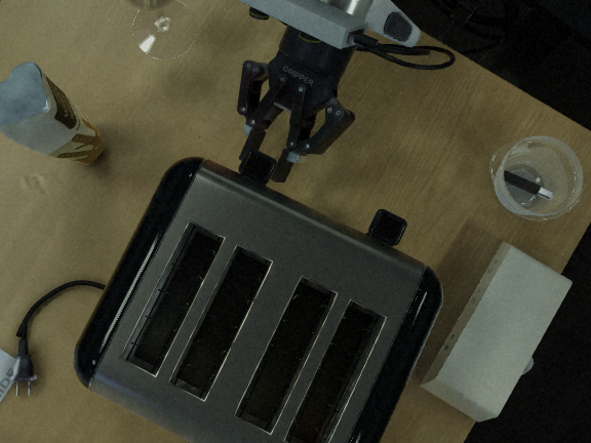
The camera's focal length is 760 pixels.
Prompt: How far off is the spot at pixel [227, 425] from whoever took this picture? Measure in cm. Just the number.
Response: 66.2

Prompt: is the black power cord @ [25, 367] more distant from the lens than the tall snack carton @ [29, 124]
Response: yes

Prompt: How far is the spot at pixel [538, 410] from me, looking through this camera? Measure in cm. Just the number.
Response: 160.3

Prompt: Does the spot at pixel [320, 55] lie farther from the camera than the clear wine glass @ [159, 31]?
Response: no

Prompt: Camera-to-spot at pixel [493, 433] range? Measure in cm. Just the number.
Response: 159.2

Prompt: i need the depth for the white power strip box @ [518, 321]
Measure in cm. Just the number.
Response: 81.9

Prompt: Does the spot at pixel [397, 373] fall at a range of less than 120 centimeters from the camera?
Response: yes

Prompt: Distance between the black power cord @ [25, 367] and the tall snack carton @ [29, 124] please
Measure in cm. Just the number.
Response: 28.2

